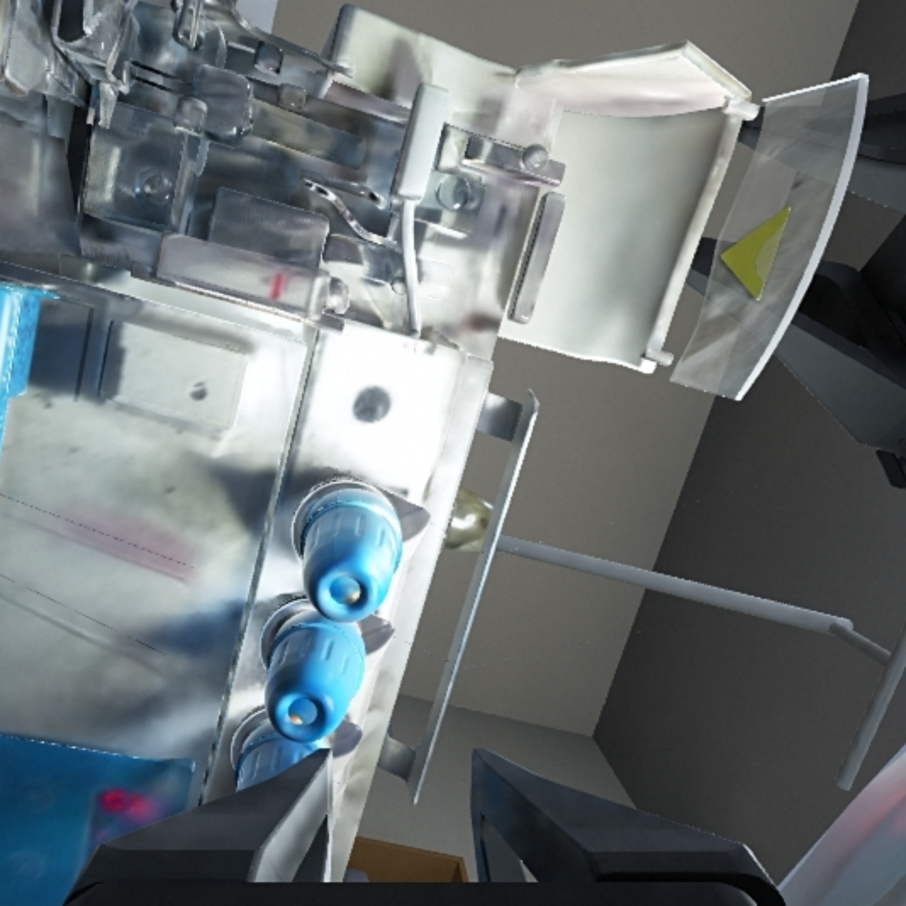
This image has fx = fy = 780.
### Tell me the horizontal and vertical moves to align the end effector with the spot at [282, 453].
left: 2.8 cm and up: 5.9 cm

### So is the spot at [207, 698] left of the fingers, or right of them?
left

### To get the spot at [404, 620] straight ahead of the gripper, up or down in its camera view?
up

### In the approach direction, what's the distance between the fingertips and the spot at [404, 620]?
5.6 cm

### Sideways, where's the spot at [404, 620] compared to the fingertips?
right: 0.2 cm

